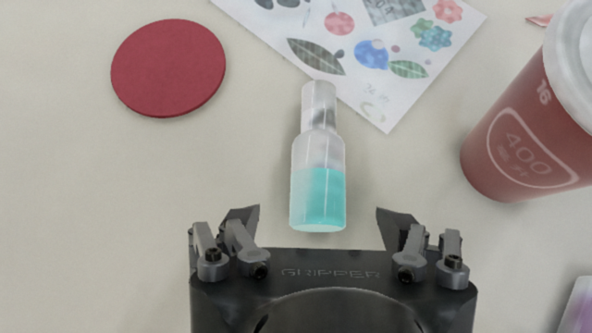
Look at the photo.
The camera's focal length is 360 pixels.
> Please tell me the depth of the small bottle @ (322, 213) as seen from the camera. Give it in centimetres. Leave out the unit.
21
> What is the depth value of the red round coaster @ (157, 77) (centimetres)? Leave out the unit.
28
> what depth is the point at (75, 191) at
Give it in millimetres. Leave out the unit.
257
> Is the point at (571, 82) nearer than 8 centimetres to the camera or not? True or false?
False
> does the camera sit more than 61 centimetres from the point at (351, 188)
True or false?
False
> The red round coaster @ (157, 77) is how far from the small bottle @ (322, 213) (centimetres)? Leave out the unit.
17
